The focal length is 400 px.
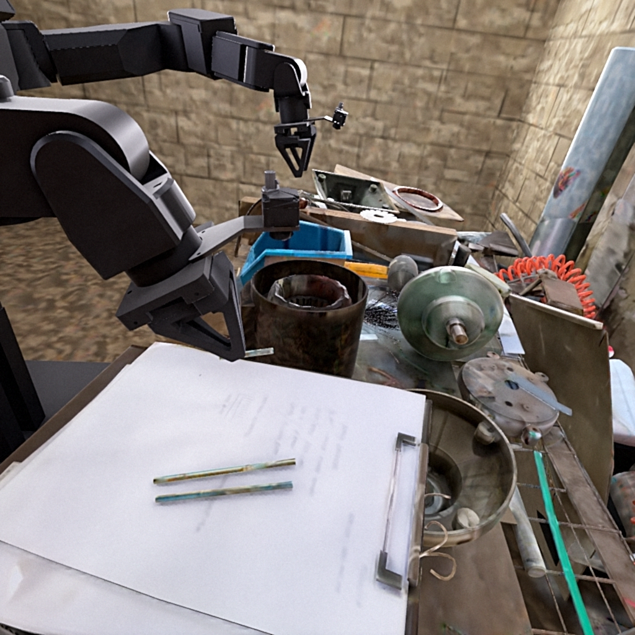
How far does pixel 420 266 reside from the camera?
0.901 m

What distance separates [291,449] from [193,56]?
33.71 inches

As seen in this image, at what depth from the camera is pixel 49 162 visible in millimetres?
211

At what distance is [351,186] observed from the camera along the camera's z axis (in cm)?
104.9

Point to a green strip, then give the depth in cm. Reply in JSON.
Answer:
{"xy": [573, 589], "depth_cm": 40.7}

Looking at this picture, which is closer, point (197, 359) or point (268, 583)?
point (268, 583)

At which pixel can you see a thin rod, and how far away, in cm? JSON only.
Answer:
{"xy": [219, 493], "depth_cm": 30.4}

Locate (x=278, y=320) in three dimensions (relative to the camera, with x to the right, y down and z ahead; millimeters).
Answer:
(-46, 3, 473)

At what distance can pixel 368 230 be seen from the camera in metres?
0.874

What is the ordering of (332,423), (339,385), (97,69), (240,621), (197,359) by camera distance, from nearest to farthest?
(240,621), (332,423), (339,385), (197,359), (97,69)

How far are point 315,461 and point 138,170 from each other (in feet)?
0.827

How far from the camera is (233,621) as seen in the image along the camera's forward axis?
0.240 meters

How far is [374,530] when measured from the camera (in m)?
0.283

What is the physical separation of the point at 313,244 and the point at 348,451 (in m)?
0.532

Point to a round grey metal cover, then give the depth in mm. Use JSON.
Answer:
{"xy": [531, 423], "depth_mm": 559}

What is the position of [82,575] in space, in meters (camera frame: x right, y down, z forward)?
(-0.156, 0.171, 0.263)

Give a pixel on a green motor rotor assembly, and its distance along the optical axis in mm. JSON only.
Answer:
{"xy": [448, 317], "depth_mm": 548}

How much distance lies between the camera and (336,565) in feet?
0.867

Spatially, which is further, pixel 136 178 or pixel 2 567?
pixel 2 567

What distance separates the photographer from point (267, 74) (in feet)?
2.411

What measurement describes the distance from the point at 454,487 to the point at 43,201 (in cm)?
42.7
